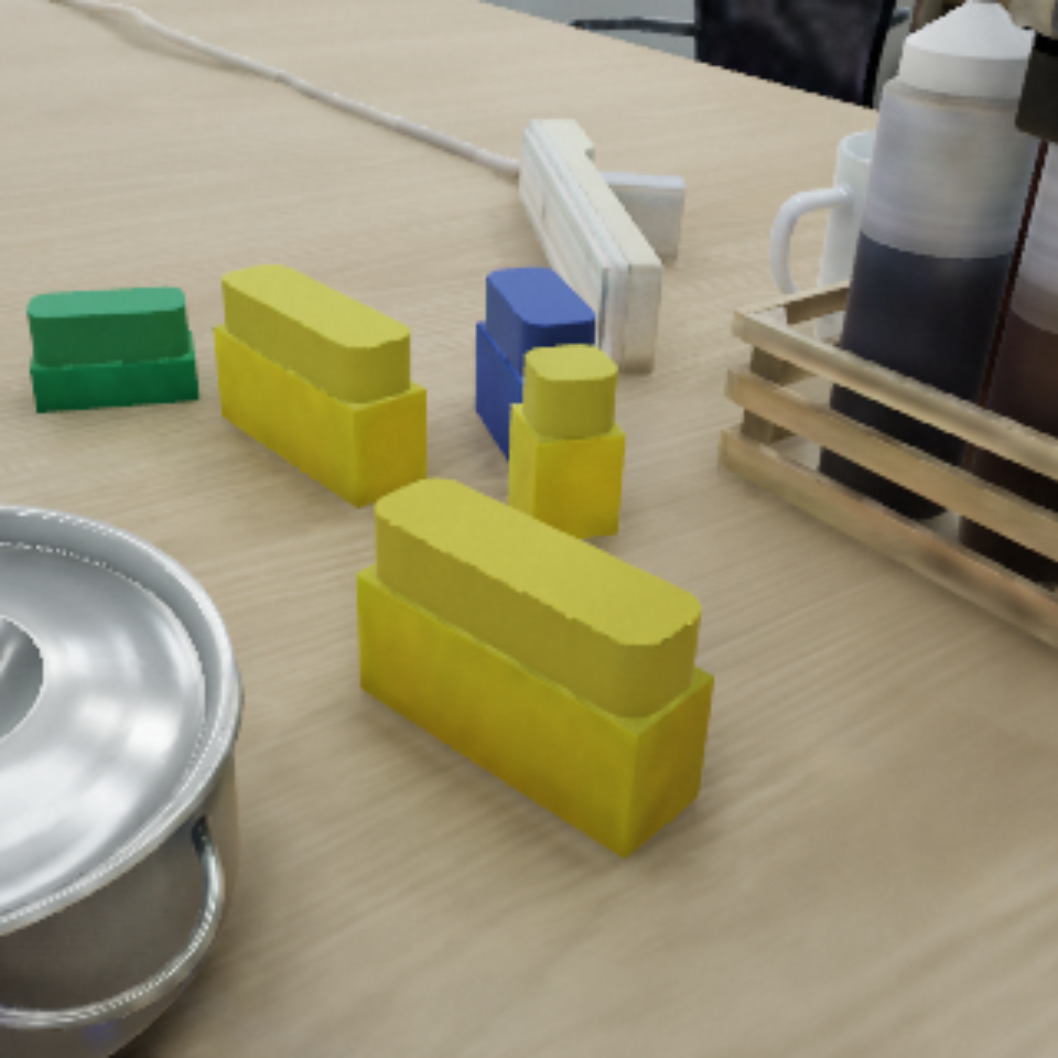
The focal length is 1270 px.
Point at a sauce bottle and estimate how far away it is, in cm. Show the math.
Location: (907, 315)
Endpoints: (859, 223), (1012, 254)
Span in the image = sqrt((1012 - 859)^2 + (254 - 223)^2) = 156 px
True span: about 4.8 cm
Depth = focal length * true span / span in the image = 1270 * 4.8 / 156 = 39.1 cm
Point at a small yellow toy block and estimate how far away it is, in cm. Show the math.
Location: (590, 451)
Endpoints: (509, 441), (624, 441)
Span in the image = 624 - 509 = 115 px
True span: about 4.1 cm
Depth = focal length * true span / span in the image = 1270 * 4.1 / 115 = 45.3 cm
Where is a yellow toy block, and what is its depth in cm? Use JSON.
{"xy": [352, 391], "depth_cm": 42.8}
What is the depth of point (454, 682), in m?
0.325
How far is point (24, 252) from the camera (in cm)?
66.3
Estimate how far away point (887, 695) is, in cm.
36.1
